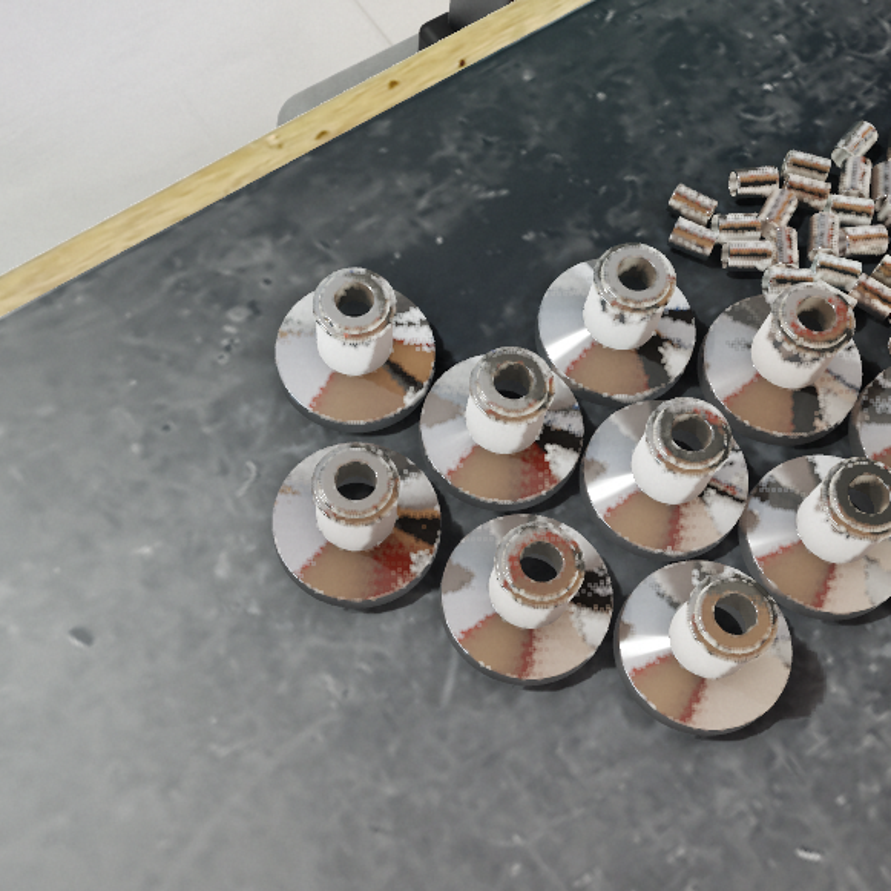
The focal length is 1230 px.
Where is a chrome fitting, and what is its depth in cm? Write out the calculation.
Position in the image: (318, 344)
Opposite edges: (299, 300), (410, 412)
Size in the image = sqrt((410 - 299)^2 + (412 - 300)^2) = 158 px
Physical size: about 5.7 cm
Distance from the camera = focal length * physical size / size in the image = 1230 * 5.7 / 158 = 44.4 cm
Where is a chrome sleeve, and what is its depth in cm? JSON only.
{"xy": [697, 210], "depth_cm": 45.4}
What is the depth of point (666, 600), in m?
0.397
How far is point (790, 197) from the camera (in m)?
0.456
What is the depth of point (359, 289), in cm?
40.5
